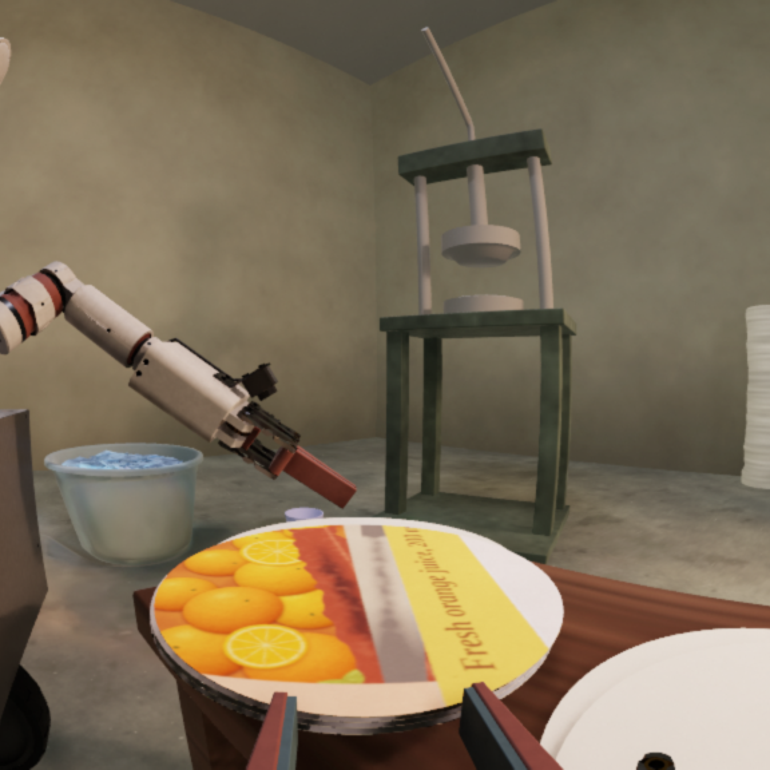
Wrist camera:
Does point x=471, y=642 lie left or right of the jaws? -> Right.
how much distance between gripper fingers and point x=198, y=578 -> Around 5.1 inches.
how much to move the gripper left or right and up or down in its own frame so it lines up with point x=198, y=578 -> 3.3 inches left / 0.8 inches up.
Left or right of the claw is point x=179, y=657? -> Left.
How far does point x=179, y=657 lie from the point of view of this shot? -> Around 6.0 inches.
